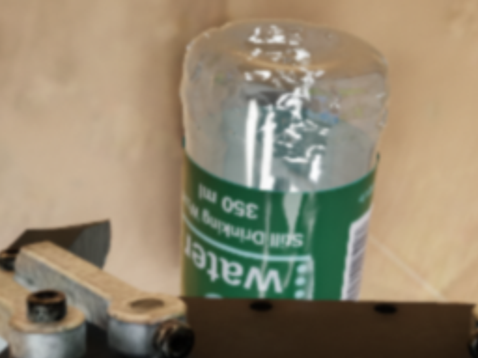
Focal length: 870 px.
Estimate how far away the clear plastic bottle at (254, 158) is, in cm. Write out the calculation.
Real span ≈ 5.3 cm
Opposite edges: (183, 158), (378, 160)
Apparent span = √((378 − 183)² + (160 − 158)²) = 195 px
Distance from the camera = focal length × real span ÷ apparent span = 870 × 5.3 ÷ 195 = 23.6 cm
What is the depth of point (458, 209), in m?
0.330
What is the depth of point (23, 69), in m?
0.236
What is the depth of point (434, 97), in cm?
30.0
